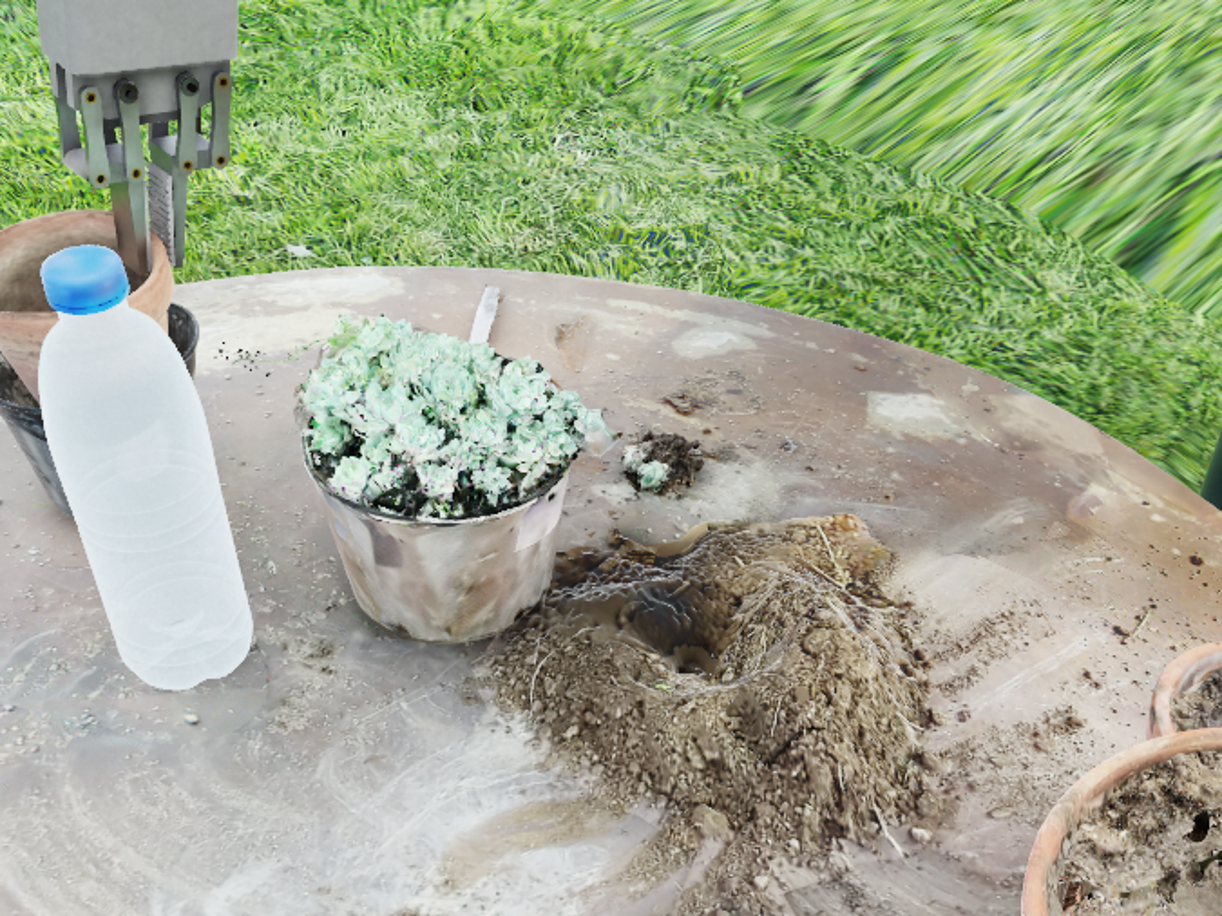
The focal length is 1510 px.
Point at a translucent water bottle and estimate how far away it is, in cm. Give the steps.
Position in the image: (180, 603)
Endpoints: (74, 516), (217, 469)
Span in the image = √((217 − 74)² + (516 − 469)²) = 151 px
Actual span ≈ 6.8 cm
Distance from the camera = focal length × actual span / span in the image = 1510 × 6.8 / 151 = 68.0 cm
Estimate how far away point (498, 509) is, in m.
0.75
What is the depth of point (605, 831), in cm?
73.7
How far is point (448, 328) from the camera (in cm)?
106.8
